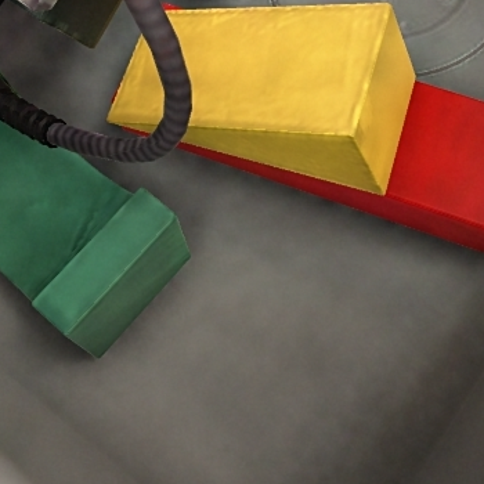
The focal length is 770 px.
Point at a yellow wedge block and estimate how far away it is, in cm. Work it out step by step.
Position in the image: (314, 78)
Edge pixels: (289, 6), (295, 172)
Size in the image = √((295 - 289)² + (172 - 6)²) = 166 px
Actual size ≈ 3.4 cm
Depth = focal length · actual size / size in the image = 770 · 3.4 / 166 = 15.8 cm
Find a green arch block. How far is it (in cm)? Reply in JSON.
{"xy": [53, 228], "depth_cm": 16.6}
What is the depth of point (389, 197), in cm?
16.1
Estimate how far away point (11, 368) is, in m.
0.154
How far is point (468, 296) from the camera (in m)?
0.165
